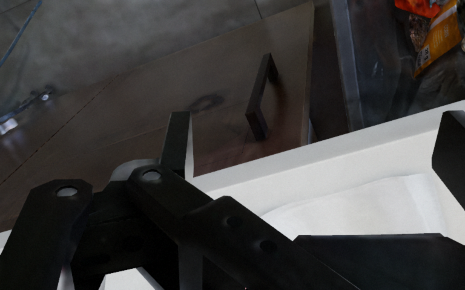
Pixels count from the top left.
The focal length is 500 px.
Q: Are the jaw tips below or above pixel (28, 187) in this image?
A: above
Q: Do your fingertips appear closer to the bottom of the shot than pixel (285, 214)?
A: no
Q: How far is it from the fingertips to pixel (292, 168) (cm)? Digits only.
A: 26.5
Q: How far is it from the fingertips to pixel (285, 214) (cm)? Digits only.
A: 29.0
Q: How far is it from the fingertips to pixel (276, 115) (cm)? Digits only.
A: 41.7
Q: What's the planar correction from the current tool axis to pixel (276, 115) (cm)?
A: right 4.0, then down 17.1
